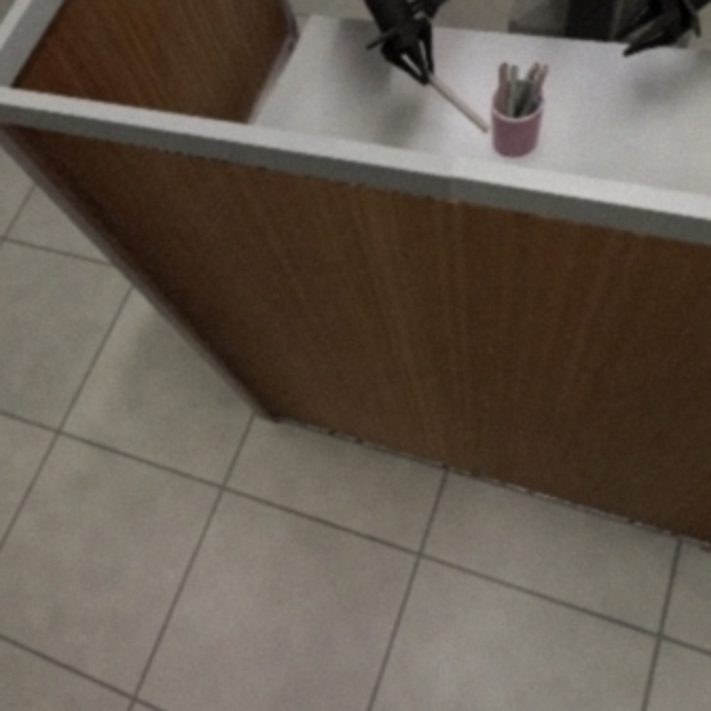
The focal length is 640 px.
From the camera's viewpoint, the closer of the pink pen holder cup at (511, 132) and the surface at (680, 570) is the pink pen holder cup at (511, 132).
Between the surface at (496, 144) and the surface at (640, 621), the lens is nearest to the surface at (496, 144).
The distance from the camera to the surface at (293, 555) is 1.69 m.
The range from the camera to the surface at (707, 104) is 1.18 m.
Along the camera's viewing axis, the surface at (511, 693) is 1.45 m out.
